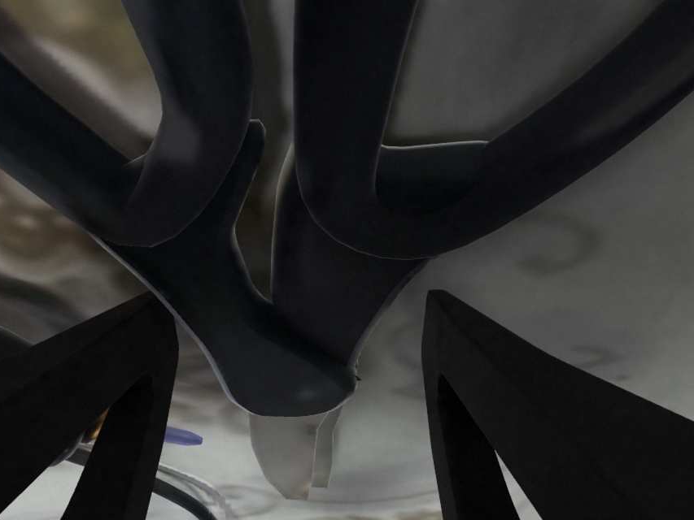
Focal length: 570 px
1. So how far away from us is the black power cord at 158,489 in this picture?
16.9 cm
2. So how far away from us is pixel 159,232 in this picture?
6.7 cm
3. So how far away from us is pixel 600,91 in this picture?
6.0 cm
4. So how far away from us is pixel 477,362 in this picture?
6.6 cm
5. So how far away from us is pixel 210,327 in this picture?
8.5 cm
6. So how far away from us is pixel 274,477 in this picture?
15.3 cm
